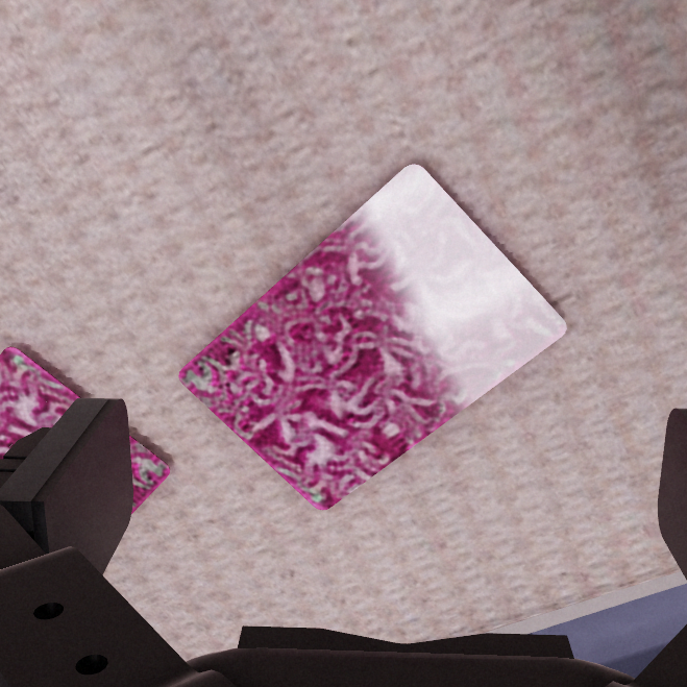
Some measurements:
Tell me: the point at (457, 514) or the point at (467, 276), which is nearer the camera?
The point at (467, 276).
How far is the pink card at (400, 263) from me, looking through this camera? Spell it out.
Two hundred twenty-two millimetres.
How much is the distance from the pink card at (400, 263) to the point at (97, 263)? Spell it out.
Seventy-nine millimetres.
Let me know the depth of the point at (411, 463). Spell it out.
Two hundred fifty millimetres.
